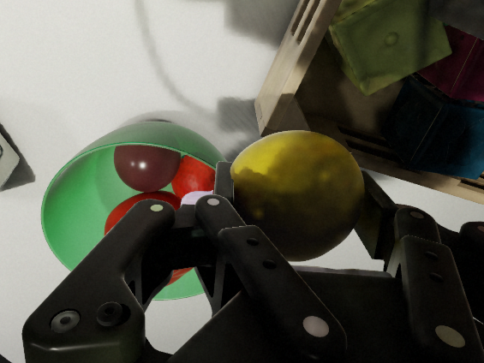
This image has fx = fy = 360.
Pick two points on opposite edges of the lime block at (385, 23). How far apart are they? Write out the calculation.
Real span: about 7.1 cm
Edges: (332, 51), (429, 2)
Span in the image = sqrt((429 - 332)^2 + (51 - 2)^2) = 109 px
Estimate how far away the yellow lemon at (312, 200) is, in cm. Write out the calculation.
Real span: about 5.1 cm
Edges: (249, 145), (349, 233)
Span in the image = sqrt((349 - 249)^2 + (233 - 145)^2) = 133 px
Depth = focal length * real span / span in the image = 360 * 5.1 / 133 = 13.8 cm
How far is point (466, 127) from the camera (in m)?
0.242
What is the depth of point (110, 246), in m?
0.095
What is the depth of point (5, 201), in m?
0.355
